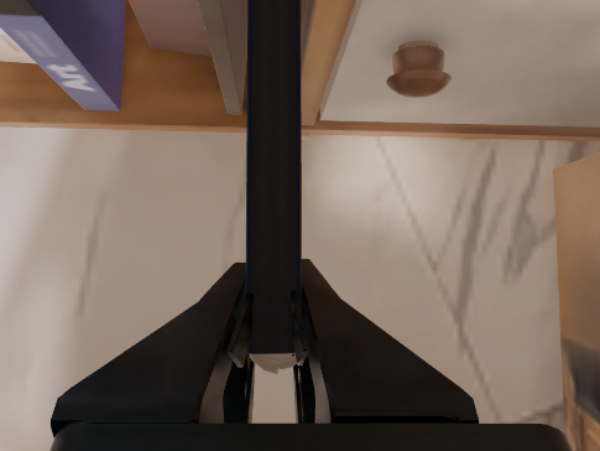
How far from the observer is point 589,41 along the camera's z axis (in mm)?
260

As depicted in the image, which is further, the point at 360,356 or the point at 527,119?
the point at 527,119

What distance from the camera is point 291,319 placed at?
0.14m

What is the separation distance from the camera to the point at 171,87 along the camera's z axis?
39.1cm

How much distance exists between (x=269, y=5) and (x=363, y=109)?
222mm

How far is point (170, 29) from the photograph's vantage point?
0.36 metres

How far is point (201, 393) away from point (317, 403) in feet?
0.08

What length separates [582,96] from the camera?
333 millimetres

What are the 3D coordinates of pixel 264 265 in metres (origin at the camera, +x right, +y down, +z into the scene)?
(-0.008, 0.009, 0.138)

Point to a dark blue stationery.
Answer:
(275, 335)

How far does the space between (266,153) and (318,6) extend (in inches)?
4.15

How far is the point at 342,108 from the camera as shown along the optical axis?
1.180 ft

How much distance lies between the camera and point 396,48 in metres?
0.27

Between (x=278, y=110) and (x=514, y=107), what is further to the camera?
(x=514, y=107)

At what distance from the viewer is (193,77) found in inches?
15.45

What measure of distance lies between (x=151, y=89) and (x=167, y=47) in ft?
0.09

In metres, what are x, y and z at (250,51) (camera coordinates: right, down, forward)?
(-0.011, -0.039, 0.143)

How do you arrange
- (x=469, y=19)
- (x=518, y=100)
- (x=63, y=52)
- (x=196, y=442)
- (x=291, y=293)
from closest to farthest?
(x=196, y=442) → (x=291, y=293) → (x=469, y=19) → (x=63, y=52) → (x=518, y=100)
